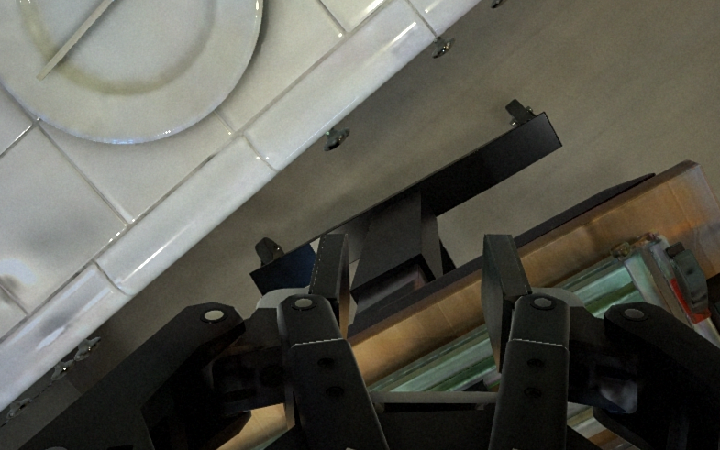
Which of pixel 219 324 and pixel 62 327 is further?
pixel 62 327

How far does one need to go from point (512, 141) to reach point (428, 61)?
26.2cm

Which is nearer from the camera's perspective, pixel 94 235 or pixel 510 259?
pixel 510 259

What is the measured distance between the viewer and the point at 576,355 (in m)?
0.163

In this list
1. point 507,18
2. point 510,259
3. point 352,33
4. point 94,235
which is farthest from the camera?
point 507,18

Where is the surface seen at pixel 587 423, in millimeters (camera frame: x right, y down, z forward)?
(183, 160, 616)

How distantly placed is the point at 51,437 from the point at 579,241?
544 mm

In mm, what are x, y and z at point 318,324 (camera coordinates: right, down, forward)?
(-9, 21, 160)

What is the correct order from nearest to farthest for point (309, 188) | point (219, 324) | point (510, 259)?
point (219, 324)
point (510, 259)
point (309, 188)

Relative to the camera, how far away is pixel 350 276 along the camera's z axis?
61.61 inches

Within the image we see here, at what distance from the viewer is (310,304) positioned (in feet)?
0.551

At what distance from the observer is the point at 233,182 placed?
23.07 inches

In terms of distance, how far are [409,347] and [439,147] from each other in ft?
2.918

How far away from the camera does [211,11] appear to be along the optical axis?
550 millimetres

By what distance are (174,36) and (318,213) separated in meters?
0.991

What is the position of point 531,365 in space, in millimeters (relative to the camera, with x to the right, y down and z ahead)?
(31, 25, 139)

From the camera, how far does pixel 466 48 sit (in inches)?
57.22

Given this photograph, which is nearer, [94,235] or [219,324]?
[219,324]

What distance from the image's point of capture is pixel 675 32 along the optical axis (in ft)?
4.650

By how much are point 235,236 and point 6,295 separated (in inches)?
37.22

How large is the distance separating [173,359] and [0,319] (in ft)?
1.777

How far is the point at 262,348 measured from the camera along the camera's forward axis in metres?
0.164

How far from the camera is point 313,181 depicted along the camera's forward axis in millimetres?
1530
